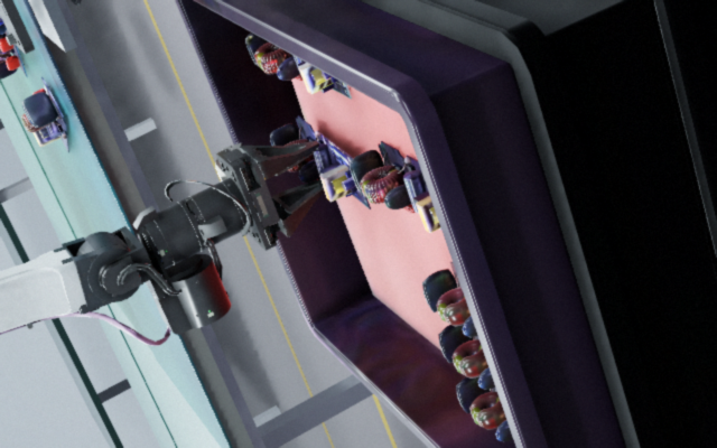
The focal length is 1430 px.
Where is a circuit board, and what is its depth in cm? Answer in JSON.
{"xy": [36, 112], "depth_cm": 172.4}
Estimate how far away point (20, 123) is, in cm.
247.1
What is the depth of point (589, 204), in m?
1.139
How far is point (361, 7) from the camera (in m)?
1.323
